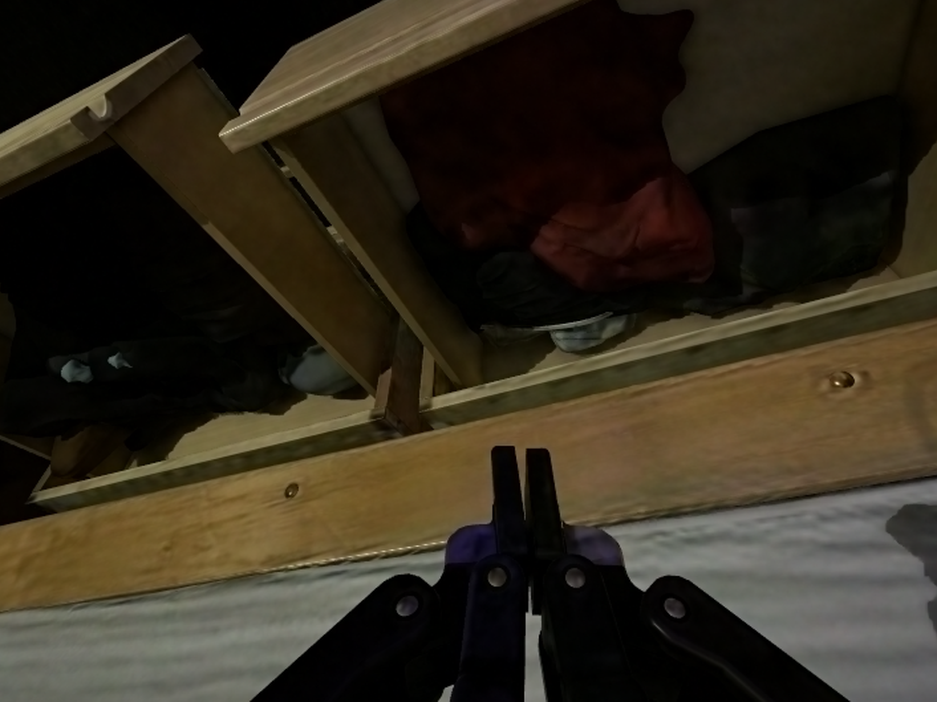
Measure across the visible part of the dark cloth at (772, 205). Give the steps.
Physical span ~ 18.5 cm
Endpoints: (752, 134), (797, 288)
Span in the image = sqrt((797 - 752)**2 + (288 - 134)**2) = 160 px
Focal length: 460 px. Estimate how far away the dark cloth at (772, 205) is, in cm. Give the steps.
Distance from the camera = focal length * physical span / span in the image = 460 * 18.5 / 160 = 53.2 cm
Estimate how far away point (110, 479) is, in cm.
69.2
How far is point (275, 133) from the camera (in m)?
0.337
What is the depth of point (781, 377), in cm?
37.0
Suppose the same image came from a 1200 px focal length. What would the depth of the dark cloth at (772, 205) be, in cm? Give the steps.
Distance from the camera = focal length * physical span / span in the image = 1200 * 18.5 / 160 = 138.8 cm
